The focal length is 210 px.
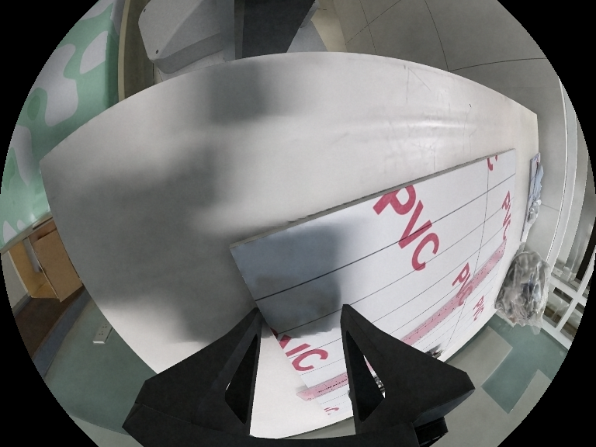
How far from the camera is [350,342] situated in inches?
3.49

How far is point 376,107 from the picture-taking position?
87 mm

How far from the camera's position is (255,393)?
13.7cm

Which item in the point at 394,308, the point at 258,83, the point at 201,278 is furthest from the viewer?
the point at 394,308

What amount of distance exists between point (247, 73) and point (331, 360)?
0.614 ft

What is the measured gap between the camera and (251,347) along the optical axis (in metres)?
0.089

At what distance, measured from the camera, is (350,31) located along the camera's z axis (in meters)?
0.606

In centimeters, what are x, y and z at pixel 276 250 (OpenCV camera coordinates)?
(-1.0, 1.2, 9.2)

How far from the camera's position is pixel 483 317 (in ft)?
0.883

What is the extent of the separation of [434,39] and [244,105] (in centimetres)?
64.3

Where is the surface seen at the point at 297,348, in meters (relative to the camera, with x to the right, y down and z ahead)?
(0.000, 0.082, 0.118)

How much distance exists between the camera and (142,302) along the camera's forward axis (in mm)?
86

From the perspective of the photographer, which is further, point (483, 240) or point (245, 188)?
point (483, 240)

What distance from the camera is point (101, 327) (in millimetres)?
464

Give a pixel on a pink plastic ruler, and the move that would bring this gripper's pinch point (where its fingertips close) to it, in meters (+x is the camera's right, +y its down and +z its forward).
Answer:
(465, 290), offset (0.180, 0.022, 0.058)

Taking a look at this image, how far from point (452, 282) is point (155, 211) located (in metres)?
0.229

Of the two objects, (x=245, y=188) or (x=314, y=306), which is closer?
(x=245, y=188)

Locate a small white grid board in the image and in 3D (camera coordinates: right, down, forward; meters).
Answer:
(529, 198), at (0.388, -0.042, 0.184)

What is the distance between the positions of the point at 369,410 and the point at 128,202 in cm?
14.3
